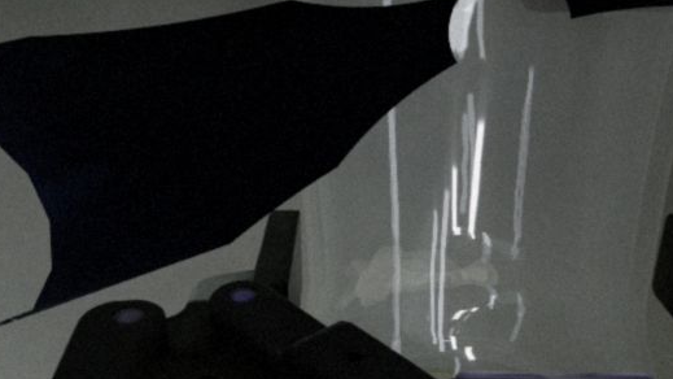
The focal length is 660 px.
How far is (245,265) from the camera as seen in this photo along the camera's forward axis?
29.77 inches

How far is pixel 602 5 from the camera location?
0.02 m

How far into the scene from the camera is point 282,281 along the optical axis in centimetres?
12.4

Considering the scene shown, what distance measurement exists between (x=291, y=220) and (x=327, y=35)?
5.21 inches

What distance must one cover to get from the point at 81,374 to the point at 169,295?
656 mm

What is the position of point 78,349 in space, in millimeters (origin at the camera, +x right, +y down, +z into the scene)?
(-39, 24, 100)

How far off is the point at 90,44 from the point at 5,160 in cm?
69.4

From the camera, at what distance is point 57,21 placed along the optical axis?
0.63 metres

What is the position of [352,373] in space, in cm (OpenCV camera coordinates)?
(0.2, 2.5, 8.8)

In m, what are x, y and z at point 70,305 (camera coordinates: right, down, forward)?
(-0.277, 0.121, 0.688)

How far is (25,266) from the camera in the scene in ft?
2.17

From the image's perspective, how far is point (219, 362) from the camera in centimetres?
11.1

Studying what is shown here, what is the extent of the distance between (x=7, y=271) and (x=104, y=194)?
716 mm

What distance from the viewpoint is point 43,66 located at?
1.7 cm

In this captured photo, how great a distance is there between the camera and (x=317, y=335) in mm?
97

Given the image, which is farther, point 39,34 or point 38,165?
point 39,34

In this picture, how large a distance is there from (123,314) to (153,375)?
11mm

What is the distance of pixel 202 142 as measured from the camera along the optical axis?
0.02 m

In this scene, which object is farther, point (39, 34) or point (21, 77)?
point (39, 34)
